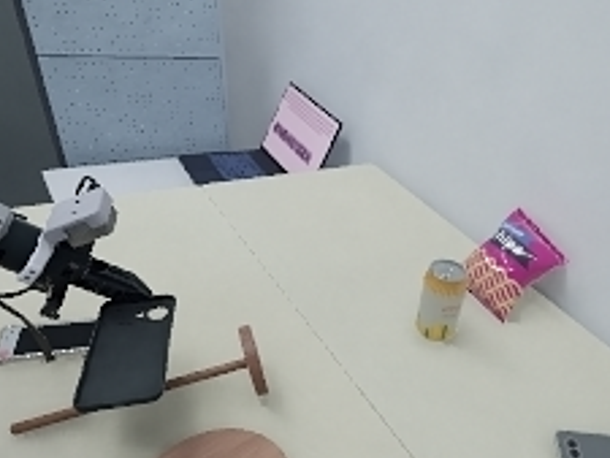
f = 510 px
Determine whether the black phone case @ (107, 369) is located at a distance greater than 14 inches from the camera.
yes
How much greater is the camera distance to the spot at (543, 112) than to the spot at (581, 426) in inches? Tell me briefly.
Something like 8 inches.
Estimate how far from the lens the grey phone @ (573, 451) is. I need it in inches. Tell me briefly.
Depth: 21 inches.
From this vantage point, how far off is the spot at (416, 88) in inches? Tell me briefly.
About 42 inches from the camera.
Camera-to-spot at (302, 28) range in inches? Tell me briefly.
I'd estimate 59 inches.
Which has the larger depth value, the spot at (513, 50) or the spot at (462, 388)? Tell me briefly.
It's the spot at (513, 50).
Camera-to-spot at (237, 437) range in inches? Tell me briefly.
About 23 inches.
